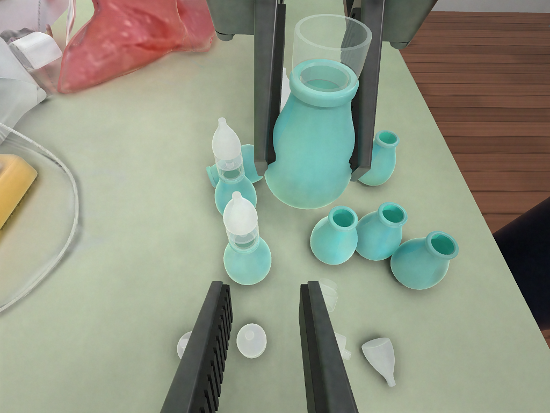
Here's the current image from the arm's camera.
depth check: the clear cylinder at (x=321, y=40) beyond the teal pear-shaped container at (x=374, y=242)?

No.

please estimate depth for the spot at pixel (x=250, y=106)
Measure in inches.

Roughly 13 in.

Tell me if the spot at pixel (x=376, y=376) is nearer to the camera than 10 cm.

No.

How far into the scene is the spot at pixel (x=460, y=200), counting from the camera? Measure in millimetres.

Roughly 261 mm.

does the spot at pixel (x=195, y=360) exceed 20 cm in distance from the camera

No.

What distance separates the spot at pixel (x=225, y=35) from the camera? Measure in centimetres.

Roughly 13 cm.

